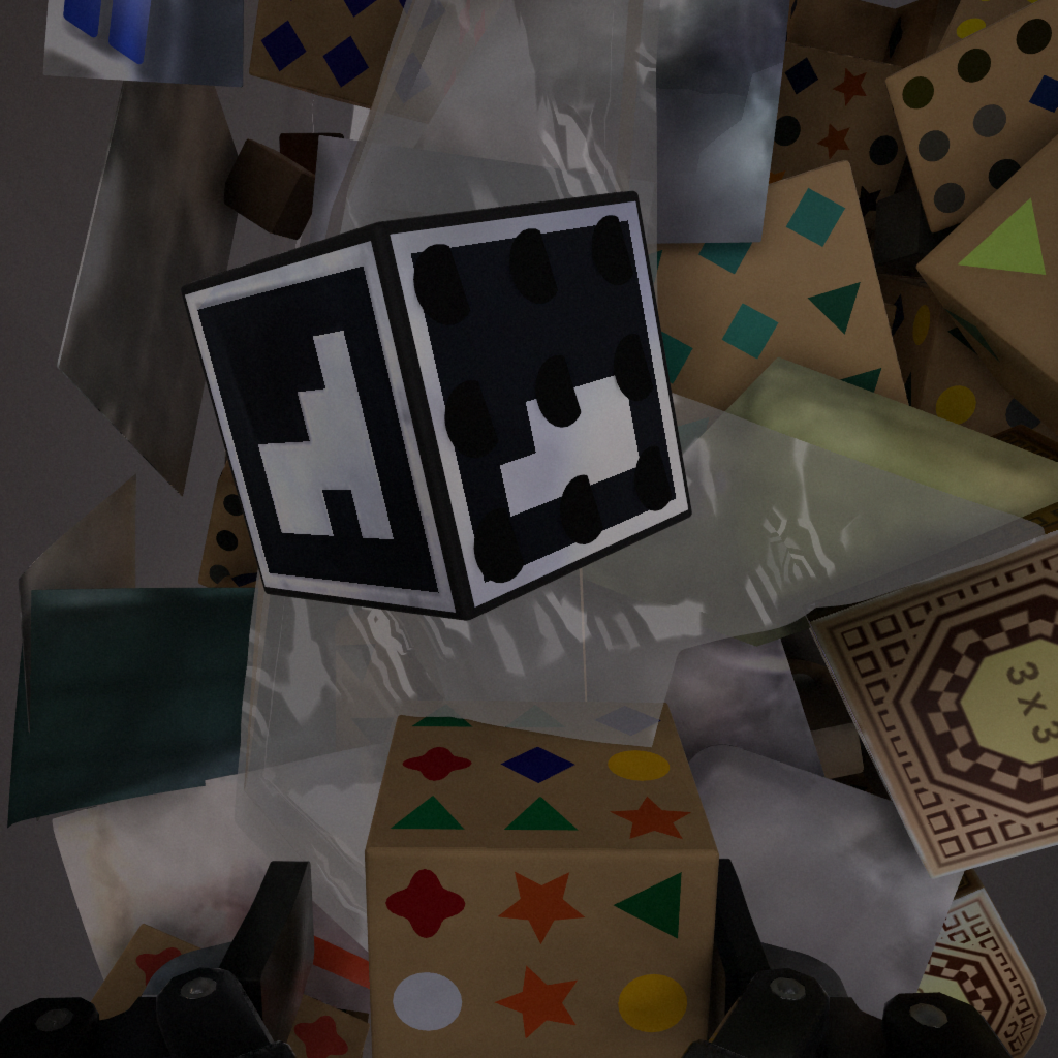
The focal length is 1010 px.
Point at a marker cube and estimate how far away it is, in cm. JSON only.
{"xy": [371, 346], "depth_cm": 14.0}
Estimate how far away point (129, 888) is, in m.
0.237
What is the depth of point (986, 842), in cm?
20.4
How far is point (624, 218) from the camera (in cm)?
16.3
